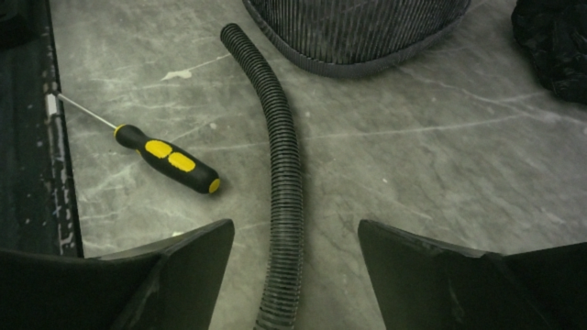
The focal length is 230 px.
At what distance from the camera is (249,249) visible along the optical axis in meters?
0.188

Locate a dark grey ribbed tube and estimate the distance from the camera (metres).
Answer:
[284, 178], 0.183 metres

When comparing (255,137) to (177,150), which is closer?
(177,150)

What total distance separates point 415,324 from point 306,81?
0.756ft

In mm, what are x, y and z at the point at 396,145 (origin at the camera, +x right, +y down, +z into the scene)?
(98, -19, 221)

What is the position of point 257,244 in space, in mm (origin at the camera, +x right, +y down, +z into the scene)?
(-29, 64, 190)

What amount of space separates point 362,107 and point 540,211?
17.2cm

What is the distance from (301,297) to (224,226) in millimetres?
101

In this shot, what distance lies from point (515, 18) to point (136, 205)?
0.438m

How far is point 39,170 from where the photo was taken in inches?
8.62

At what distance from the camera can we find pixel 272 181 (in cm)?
18.9

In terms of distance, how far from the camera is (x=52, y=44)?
0.288 m

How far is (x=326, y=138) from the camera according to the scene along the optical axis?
22.6 cm

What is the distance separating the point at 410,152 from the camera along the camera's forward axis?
0.715 ft

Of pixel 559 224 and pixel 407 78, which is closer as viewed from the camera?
pixel 559 224

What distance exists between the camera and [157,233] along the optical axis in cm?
19.5

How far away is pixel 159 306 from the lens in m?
0.061

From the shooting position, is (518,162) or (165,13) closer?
(518,162)

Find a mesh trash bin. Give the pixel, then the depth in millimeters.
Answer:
[440, 27], 256 millimeters
